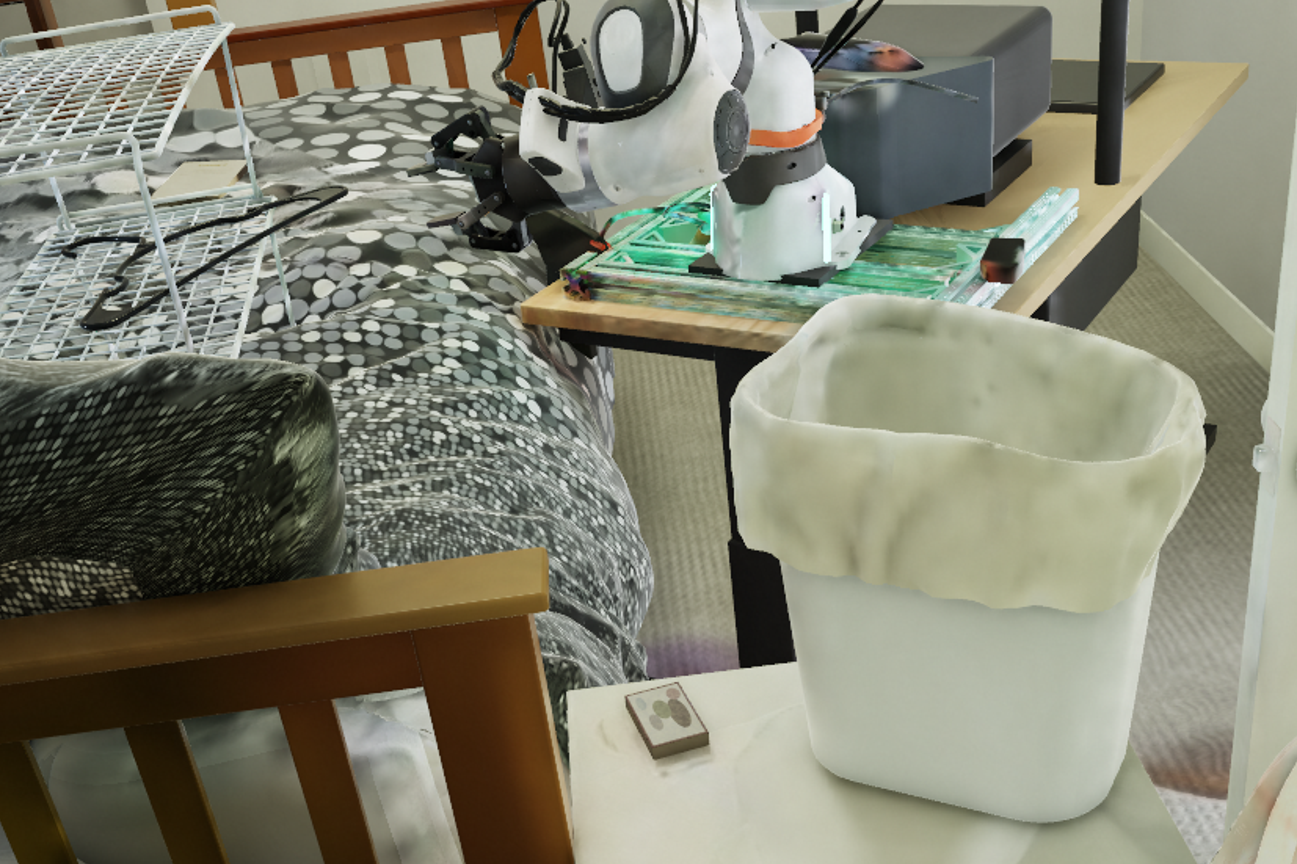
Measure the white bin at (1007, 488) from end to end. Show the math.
Actual size ≈ 33.2 cm
Opposite edges: (879, 787), (998, 310)
Size in pixels = sqrt((998 - 879)^2 + (787 - 310)^2) = 492 px
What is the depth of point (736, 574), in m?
2.00
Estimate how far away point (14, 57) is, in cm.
165.6
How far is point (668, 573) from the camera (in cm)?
273.5
